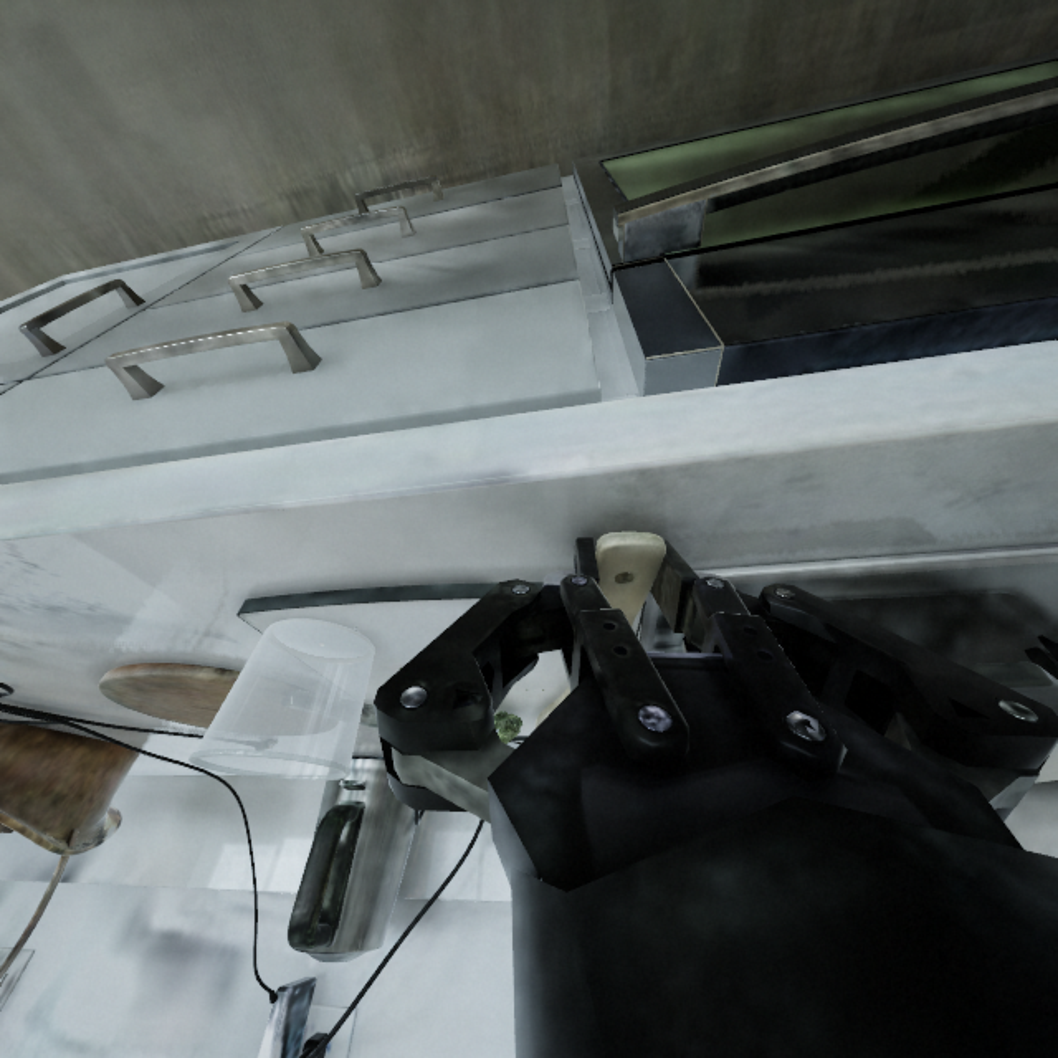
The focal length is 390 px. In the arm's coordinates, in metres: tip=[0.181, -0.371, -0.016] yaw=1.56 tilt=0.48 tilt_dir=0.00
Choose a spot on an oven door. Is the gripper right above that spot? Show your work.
Oven door: at (885, 131)
Going straight down, the gripper lands at: (618, 550)
Gap right in the picture ≈ 0.174 m
Gap up in the picture ≈ 0.111 m
Picture right, in the arm's axes = (cos(yaw), sin(yaw)) = (cos(1.56), sin(1.56)) = (0.011, 1.000)
Picture up, in the arm's axes = (-sin(yaw), cos(yaw)) = (-1.000, 0.011)
Move = gap right · picture right + gap up · picture up = 0.174 · (0.011, 1.000) + 0.111 · (-1.000, 0.011) = (-0.109, 0.175) m
New position = tip + move = (0.181, -0.371) + (-0.109, 0.175) = (0.072, -0.196) m
Length of the move = √((-0.109)² + 0.175²) = 0.206 m
Lined up (within 0.02 m)? 0.206 ≥ 0.02, so no
